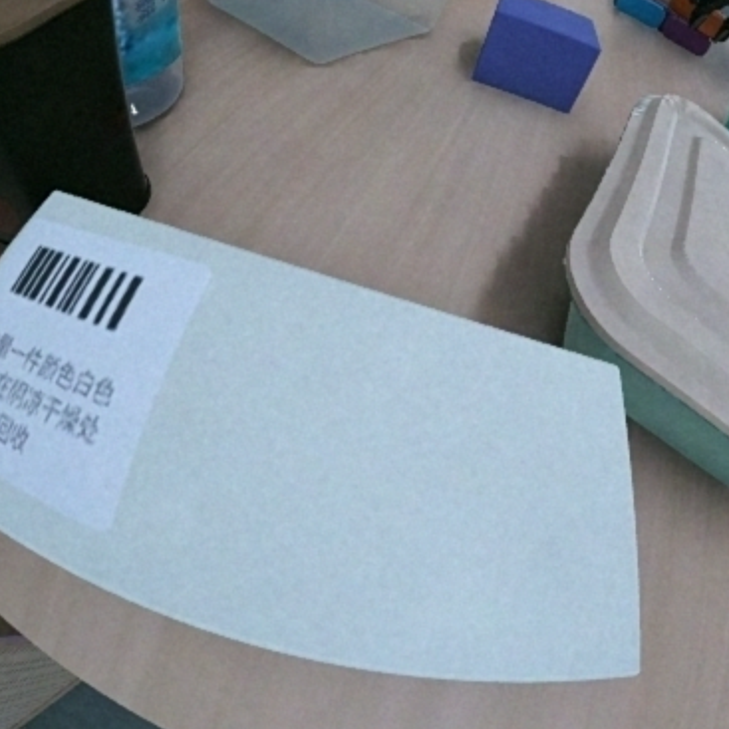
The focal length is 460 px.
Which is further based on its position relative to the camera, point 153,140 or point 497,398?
point 153,140

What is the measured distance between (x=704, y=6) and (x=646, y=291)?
0.481m

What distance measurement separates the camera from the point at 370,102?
0.196m

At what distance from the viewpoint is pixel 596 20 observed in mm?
325

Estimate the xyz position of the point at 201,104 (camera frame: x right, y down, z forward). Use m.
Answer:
(-0.082, -0.116, 0.185)

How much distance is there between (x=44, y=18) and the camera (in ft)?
0.233

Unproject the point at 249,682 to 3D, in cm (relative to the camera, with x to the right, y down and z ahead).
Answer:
(-3.2, 7.8, 9.5)

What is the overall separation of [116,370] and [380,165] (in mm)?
142

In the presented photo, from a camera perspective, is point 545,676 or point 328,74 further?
point 328,74

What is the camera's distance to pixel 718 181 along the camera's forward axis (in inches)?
4.72

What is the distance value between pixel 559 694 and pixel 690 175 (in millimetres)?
171

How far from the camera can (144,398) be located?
67 mm

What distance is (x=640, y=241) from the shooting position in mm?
100

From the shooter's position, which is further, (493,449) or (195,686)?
(195,686)

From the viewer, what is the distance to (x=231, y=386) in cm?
6.9

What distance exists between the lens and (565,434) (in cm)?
7.0

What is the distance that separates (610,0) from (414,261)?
0.548 metres
